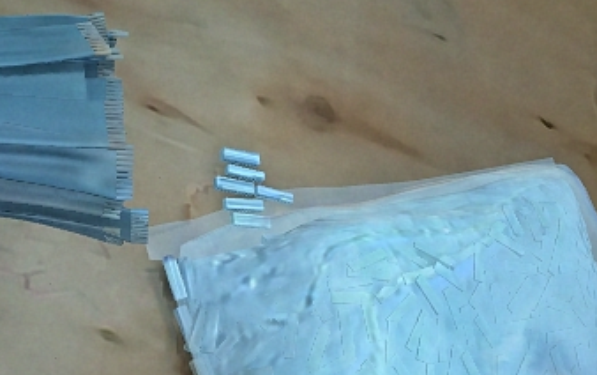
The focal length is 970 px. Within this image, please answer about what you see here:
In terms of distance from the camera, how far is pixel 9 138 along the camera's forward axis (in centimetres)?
17.9

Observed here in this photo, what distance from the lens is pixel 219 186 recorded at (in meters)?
0.309

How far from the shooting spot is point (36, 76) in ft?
0.617

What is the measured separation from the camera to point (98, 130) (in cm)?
18.7

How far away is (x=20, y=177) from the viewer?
0.594 feet

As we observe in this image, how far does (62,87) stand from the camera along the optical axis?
18.9 centimetres

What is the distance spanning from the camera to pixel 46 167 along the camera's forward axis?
183 millimetres
